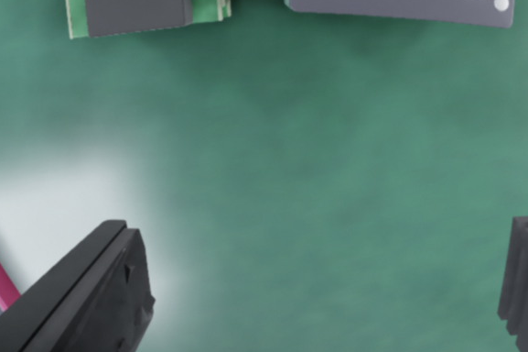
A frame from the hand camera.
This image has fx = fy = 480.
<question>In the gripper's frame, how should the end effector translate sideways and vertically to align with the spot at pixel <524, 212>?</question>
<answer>6.5cm to the right, 2.1cm down</answer>
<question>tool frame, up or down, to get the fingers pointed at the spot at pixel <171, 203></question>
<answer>down</answer>
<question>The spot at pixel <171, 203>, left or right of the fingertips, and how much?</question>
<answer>4.2cm to the left</answer>
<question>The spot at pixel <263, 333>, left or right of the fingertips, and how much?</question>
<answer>1.8cm to the left</answer>
